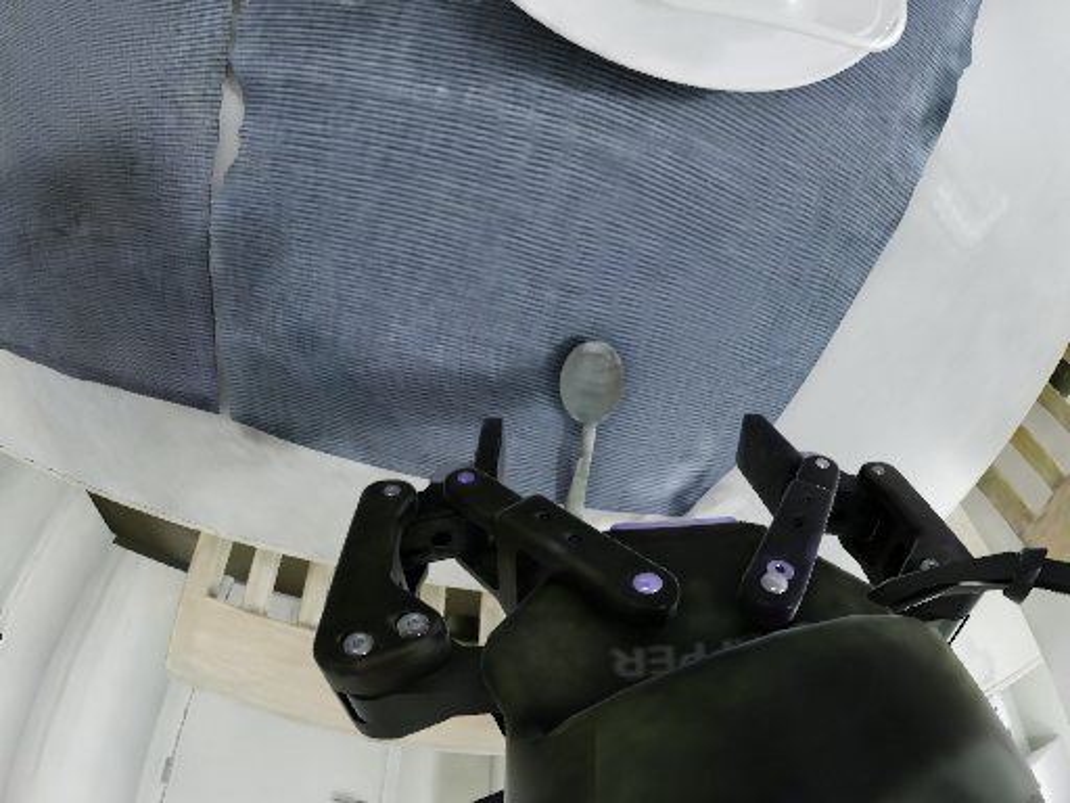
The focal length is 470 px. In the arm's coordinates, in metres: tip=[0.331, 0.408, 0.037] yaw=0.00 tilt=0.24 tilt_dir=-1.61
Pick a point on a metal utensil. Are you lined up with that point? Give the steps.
Metal utensil: at (600, 392)
Going straight down, the gripper lands at: (603, 346)
Gap right in the image ≈ 0.001 m
Gap up in the image ≈ -0.031 m
Image right, in the arm's axes = (cos(yaw), sin(yaw)) = (cos(0.00), sin(0.00)) = (1.000, 0.000)
Image up, in the arm's axes = (-sin(yaw), cos(yaw)) = (0.000, 1.000)
Move = gap right × image right + gap up × image up = 0.001 × (1.000, 0.000) + (-0.031) × (0.000, 1.000) = (0.001, -0.031) m
New position = tip + move = (0.331, 0.408) + (0.001, -0.031) = (0.332, 0.377) m
Distance to move = √(0.001² + (-0.031)²) = 0.031 m
Lined up (within 0.02 m)? 0.031 ≥ 0.02, so no
